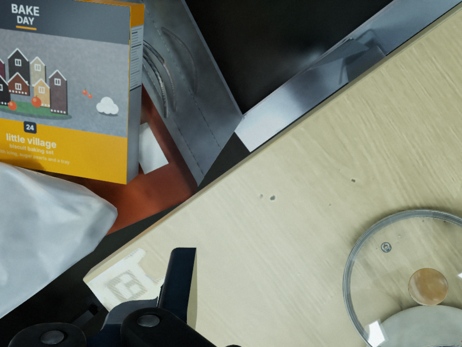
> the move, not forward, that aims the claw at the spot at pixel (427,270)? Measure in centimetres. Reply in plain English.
Depth aside, aligning with the spot at pixel (427,270) needs a move of 15.2 cm right and 15.9 cm down.
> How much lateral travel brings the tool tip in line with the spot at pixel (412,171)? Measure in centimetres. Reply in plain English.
Measured sideways from the fingers, the position of the spot at pixel (412,171) is 15.4 cm right.
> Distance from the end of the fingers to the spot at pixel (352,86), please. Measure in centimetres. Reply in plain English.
The separation between the fingertips and the spot at pixel (352,86) measures 41.1 cm.
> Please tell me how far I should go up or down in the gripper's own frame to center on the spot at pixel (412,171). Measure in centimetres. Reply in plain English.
The up/down offset of the spot at pixel (412,171) from the tool axis, in the gripper's own frame, is 8.3 cm down.
